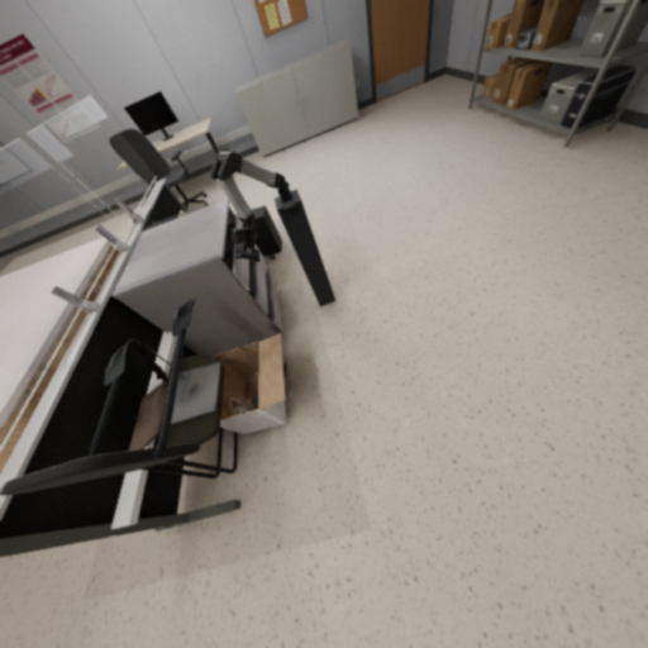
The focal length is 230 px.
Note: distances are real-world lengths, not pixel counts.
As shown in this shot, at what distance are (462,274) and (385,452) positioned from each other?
1.376 metres

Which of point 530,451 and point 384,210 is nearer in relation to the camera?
point 530,451

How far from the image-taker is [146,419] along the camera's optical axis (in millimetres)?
1136

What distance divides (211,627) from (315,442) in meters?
0.877

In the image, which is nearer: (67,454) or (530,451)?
(67,454)

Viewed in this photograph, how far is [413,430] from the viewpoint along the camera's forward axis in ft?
4.191

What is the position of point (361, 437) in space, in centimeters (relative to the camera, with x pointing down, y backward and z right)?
(64.3, -132.6, 21.2)

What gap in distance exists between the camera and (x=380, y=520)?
1109mm

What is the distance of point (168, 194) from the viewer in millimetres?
2077

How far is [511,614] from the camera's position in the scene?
2.855 feet

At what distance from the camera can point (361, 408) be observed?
1413mm

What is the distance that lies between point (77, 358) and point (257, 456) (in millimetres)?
1007

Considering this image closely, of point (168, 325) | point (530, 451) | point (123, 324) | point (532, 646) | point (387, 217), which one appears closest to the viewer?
point (532, 646)

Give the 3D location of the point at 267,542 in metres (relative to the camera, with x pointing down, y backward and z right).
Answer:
(1.098, -1.175, -0.283)

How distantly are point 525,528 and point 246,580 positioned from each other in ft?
4.197

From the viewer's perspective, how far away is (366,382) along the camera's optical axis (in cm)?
149.0

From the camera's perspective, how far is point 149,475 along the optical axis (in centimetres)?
112.8

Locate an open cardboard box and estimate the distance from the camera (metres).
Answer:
(246, 377), 1.713 metres
